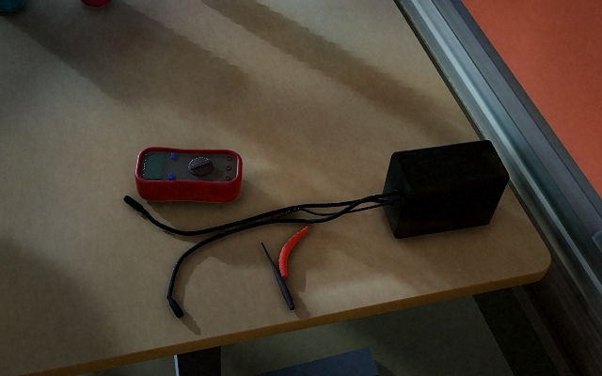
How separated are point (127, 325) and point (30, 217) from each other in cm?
21.6

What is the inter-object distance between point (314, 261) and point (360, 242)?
0.236 ft

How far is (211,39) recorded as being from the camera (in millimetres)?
1257

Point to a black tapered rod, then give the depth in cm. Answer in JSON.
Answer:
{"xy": [285, 294], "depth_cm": 93.6}

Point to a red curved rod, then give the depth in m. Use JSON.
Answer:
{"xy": [285, 251], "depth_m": 0.977}

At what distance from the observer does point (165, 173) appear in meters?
1.009

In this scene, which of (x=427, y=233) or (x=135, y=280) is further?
(x=427, y=233)

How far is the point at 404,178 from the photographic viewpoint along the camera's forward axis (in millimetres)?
951

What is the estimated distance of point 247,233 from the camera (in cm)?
100.4

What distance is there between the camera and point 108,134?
109.9cm

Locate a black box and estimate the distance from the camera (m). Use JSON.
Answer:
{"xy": [452, 193], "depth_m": 0.959}

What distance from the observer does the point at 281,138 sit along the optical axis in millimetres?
1121

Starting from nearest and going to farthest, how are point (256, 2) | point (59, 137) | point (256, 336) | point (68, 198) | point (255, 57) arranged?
1. point (256, 336)
2. point (68, 198)
3. point (59, 137)
4. point (255, 57)
5. point (256, 2)

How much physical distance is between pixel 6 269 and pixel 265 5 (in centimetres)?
65.1

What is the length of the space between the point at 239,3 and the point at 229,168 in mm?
427

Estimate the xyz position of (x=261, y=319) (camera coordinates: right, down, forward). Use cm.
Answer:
(-4.8, 16.1, 92.2)

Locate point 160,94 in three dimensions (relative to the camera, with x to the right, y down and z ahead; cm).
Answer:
(-21.7, -14.5, 116.2)

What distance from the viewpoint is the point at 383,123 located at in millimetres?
1158

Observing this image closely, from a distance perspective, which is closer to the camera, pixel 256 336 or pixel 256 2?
pixel 256 336

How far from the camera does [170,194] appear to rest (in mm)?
1009
